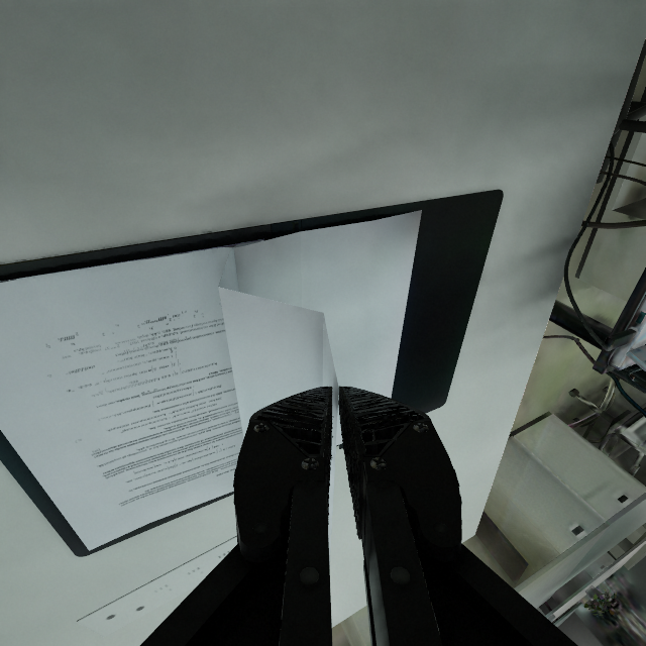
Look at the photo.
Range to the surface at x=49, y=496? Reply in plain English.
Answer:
From the viewpoint of this photo, the surface at x=49, y=496 is 32 cm away.
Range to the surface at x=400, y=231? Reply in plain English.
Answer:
From the viewpoint of this photo, the surface at x=400, y=231 is 35 cm away.
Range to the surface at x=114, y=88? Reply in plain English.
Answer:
From the viewpoint of this photo, the surface at x=114, y=88 is 21 cm away.
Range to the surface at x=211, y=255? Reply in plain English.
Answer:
From the viewpoint of this photo, the surface at x=211, y=255 is 27 cm away.
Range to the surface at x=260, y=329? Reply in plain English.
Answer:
From the viewpoint of this photo, the surface at x=260, y=329 is 23 cm away.
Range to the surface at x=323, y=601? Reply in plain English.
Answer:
From the viewpoint of this photo, the surface at x=323, y=601 is 6 cm away.
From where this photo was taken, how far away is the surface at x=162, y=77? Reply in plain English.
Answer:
The surface at x=162, y=77 sits 22 cm from the camera.
